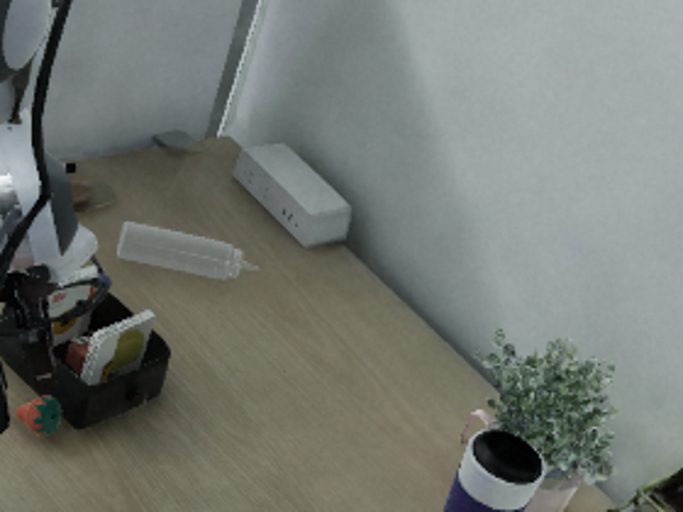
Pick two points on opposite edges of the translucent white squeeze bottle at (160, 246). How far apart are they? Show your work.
Physical span ≈ 15.6 cm
Edge pixels: (119, 238), (234, 263)
Span in pixels = √((234 - 119)² + (263 - 238)²) = 118 px
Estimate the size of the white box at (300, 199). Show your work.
Physical span ≈ 19.5 cm
Edge pixels: (250, 149), (342, 241)
Span in pixels = √((342 - 250)² + (241 - 149)²) = 130 px
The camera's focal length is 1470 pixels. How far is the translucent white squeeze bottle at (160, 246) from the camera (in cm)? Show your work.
Depth = focal length · physical span / span in pixels = 1470 · 15.6 / 118 = 194.3 cm
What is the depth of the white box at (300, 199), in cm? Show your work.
Depth = focal length · physical span / span in pixels = 1470 · 19.5 / 130 = 220.5 cm
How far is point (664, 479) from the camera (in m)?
1.746
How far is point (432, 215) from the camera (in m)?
2.050
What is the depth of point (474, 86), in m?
1.950
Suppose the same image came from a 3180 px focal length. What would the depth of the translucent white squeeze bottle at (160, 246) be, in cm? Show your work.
Depth = focal length · physical span / span in pixels = 3180 · 15.6 / 118 = 420.4 cm
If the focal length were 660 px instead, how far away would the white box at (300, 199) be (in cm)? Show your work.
Depth = focal length · physical span / span in pixels = 660 · 19.5 / 130 = 99.0 cm
